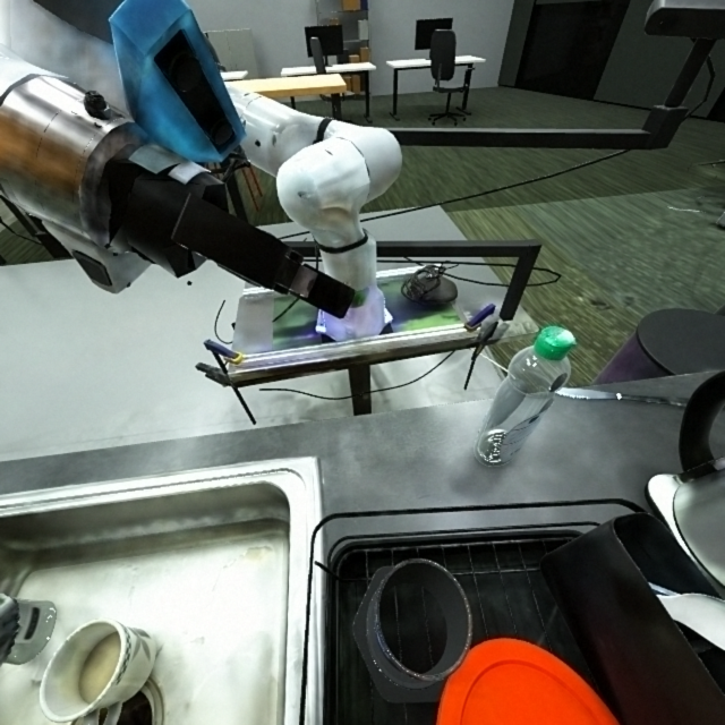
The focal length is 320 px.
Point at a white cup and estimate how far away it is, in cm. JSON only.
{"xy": [99, 681], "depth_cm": 38.7}
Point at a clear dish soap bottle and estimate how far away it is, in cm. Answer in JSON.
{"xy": [502, 445], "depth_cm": 39.8}
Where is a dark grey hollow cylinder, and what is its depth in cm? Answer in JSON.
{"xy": [431, 573], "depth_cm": 25.8}
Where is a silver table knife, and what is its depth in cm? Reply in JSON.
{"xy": [651, 400], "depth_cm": 51.5}
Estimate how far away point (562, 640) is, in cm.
31.4
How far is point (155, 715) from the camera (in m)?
0.40
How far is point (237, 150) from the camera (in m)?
0.30
